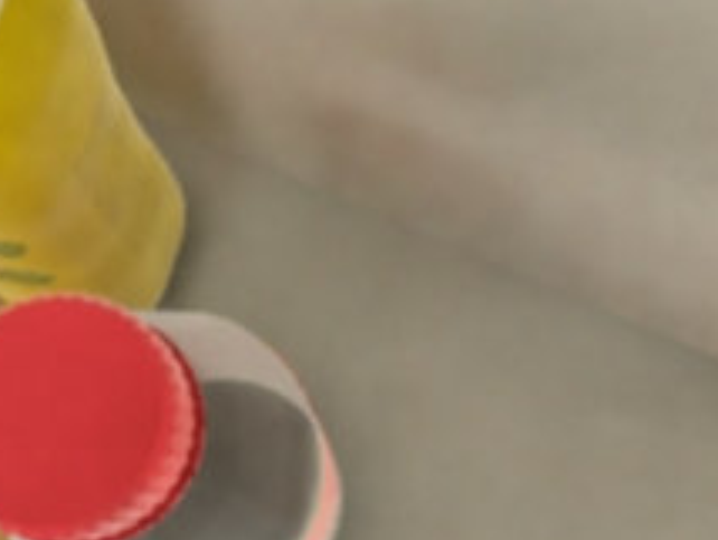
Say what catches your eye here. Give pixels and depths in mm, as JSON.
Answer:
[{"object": "yellow drink bottle", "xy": [21, 189], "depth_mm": 245}]

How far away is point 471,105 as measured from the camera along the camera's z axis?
27.2cm

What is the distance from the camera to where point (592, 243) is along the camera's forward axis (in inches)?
12.83

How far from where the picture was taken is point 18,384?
148 mm

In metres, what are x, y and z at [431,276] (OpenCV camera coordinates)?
(0.023, 0.002, 0.385)

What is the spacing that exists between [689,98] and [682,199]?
0.05m

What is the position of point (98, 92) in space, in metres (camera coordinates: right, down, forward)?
(-0.057, -0.039, 0.265)

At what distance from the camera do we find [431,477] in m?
0.37

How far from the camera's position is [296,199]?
1.284ft

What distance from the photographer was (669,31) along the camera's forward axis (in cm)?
20.4

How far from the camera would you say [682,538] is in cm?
36.4

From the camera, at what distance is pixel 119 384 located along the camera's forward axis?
0.15 metres
